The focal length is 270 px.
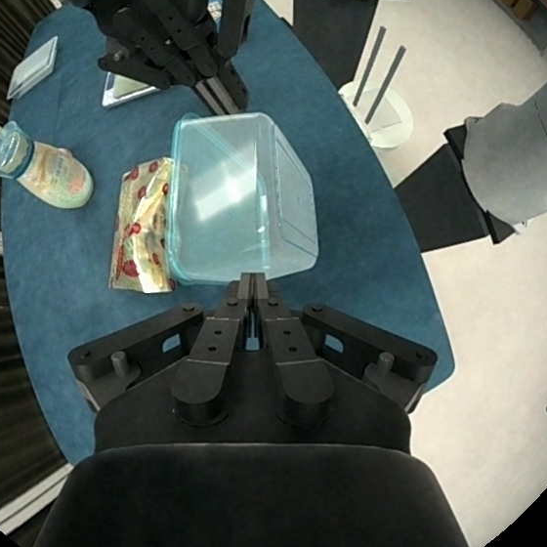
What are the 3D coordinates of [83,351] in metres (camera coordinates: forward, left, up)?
(0.069, 0.061, -0.028)

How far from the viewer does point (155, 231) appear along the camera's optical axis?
0.799 ft

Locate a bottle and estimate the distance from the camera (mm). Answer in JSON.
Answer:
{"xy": [72, 185], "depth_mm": 244}

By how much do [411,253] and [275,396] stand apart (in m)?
0.271

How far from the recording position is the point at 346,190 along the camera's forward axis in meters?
0.283

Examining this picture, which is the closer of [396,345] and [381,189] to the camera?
[396,345]

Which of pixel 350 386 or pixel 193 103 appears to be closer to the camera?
pixel 350 386

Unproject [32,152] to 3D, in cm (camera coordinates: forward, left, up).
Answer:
(17.2, 24.6, 11.4)

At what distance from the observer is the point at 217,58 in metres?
0.115

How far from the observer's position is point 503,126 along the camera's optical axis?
197 millimetres

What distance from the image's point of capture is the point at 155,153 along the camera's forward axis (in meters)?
0.287

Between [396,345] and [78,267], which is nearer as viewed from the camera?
[396,345]

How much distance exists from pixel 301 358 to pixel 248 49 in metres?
0.414

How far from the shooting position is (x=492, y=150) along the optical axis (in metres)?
0.222

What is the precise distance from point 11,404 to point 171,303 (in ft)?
1.331

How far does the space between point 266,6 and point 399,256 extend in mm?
466

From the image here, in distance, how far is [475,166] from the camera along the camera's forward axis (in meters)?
0.256

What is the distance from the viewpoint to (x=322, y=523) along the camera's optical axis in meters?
0.018
